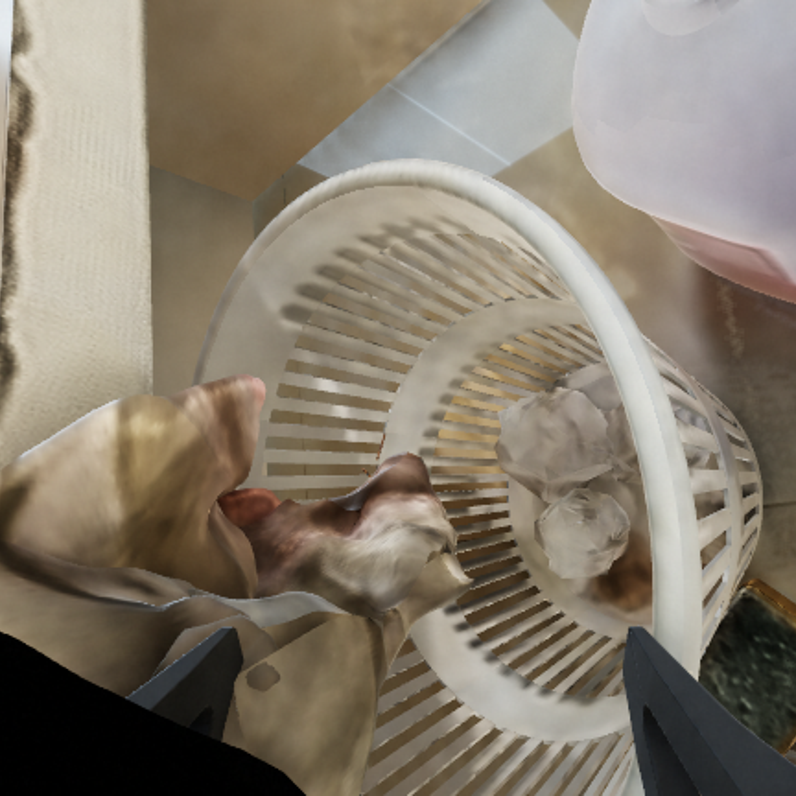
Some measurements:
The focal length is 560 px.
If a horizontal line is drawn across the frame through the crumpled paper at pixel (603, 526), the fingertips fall below it.
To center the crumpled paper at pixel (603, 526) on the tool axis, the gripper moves 9.7 cm to the right and 14.3 cm down.
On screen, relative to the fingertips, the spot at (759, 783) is lower.
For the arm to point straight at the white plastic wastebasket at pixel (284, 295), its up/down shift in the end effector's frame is 2.8 cm up.
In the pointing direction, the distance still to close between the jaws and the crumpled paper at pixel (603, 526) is 23.1 cm.
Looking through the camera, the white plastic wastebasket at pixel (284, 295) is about 29.5 cm away.
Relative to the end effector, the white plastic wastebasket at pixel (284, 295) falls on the left.
